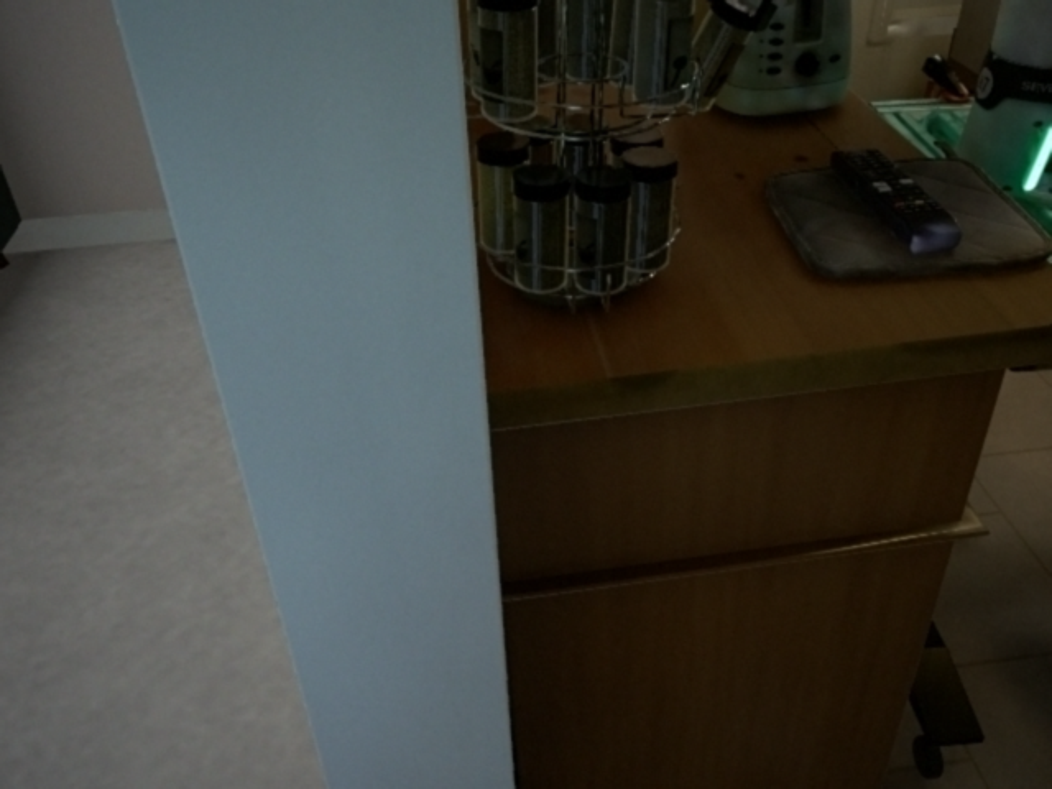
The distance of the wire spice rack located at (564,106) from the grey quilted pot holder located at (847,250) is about 299mm.
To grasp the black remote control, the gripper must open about 50mm.
